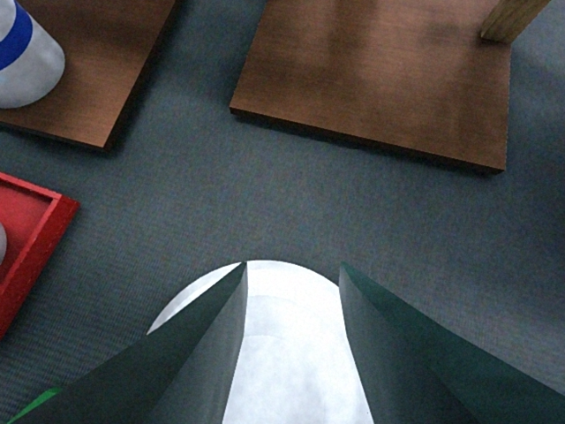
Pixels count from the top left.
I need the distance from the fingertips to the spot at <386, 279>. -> 0.070 m
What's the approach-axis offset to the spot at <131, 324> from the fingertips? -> 0.028 m
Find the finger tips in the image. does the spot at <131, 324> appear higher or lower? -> lower
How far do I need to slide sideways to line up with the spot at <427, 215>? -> right 0.073 m
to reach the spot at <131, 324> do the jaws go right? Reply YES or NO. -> NO
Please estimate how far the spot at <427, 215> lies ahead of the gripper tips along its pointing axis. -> 0.062 m
